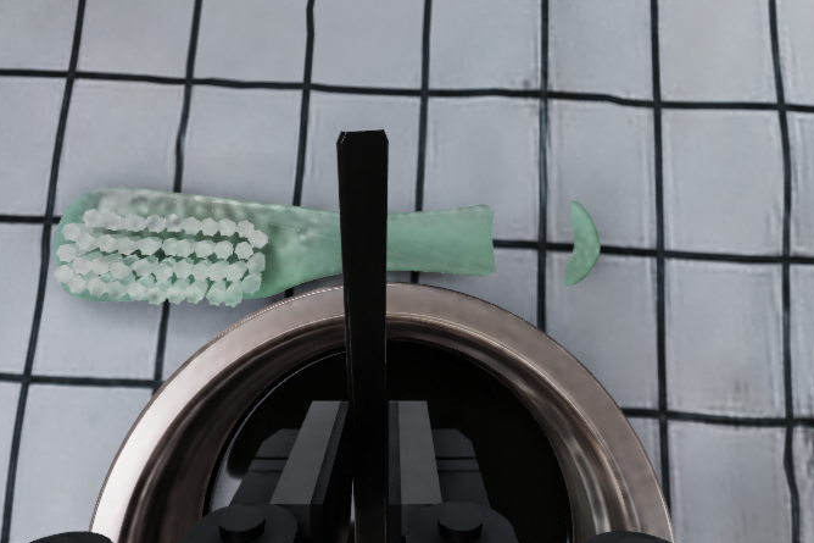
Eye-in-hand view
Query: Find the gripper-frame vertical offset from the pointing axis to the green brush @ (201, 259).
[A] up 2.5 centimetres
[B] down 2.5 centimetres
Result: A
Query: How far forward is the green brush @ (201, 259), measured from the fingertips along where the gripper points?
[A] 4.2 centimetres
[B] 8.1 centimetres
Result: B
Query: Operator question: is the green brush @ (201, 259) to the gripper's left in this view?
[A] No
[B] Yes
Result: B
